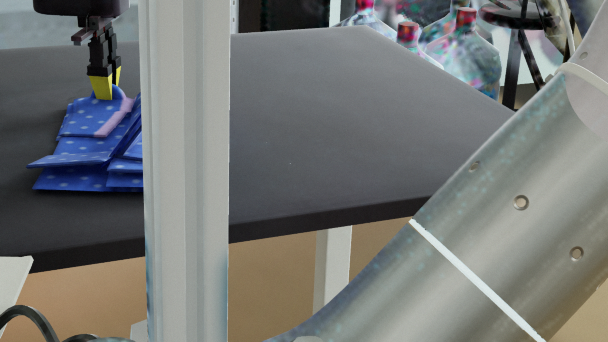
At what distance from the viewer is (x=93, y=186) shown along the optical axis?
102.5 centimetres

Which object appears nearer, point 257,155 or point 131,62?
point 257,155

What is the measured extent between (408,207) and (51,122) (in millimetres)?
472

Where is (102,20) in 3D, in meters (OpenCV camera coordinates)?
(-0.247, -0.184, 1.182)

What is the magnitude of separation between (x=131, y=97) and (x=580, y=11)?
2.422 ft

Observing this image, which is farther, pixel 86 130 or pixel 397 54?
pixel 397 54

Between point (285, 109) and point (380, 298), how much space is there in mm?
701

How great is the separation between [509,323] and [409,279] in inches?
2.67

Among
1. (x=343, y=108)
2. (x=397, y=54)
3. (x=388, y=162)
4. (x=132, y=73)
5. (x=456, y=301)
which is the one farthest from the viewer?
(x=397, y=54)

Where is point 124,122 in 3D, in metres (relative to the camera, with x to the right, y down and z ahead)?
(-0.225, -0.061, 1.214)

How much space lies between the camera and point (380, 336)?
609 mm

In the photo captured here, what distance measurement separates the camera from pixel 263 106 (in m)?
1.306

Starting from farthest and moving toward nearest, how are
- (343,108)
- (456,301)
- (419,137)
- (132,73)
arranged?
(132,73)
(343,108)
(419,137)
(456,301)

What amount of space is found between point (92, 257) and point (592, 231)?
51.4 cm

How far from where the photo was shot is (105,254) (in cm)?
94.4

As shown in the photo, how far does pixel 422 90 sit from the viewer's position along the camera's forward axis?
1398 mm

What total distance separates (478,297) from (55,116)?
0.783 metres

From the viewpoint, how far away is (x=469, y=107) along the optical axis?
1337 millimetres

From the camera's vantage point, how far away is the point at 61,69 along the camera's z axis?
1.423m

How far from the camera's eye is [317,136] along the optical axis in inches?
47.67

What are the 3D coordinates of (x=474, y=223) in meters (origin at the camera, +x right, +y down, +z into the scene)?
(0.108, 0.033, 0.611)

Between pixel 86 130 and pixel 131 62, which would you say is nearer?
pixel 86 130

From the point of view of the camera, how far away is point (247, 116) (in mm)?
1269
